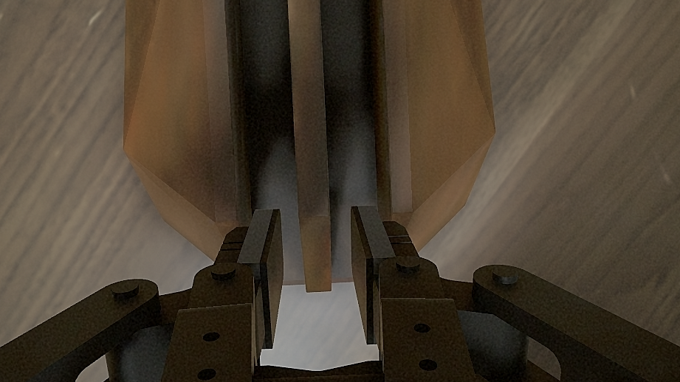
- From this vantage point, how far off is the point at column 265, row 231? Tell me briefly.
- Estimated at 137 millimeters.
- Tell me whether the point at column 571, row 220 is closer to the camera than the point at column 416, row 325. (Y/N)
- N
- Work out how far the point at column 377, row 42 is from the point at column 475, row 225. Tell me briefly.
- roughly 85 millimeters
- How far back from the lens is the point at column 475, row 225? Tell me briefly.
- 223 millimeters from the camera.
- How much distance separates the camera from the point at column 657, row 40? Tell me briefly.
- It's roughly 221 millimeters from the lens.
